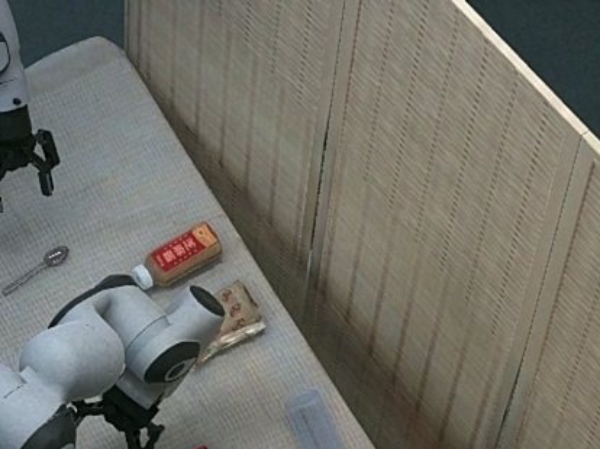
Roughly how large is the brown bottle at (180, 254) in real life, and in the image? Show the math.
Real span: about 13.0 cm
Edges: (149, 272), (217, 235)
Apparent span = sqrt((217 - 149)^2 + (272 - 235)^2) = 77 px
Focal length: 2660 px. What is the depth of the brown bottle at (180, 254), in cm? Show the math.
Distance = focal length * real span / apparent span = 2660 * 13.0 / 77 = 449.1 cm
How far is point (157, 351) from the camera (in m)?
3.942
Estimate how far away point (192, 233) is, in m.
4.432
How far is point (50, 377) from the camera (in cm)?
364.4
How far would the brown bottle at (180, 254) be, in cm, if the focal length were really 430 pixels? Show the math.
Distance = focal length * real span / apparent span = 430 * 13.0 / 77 = 72.6 cm
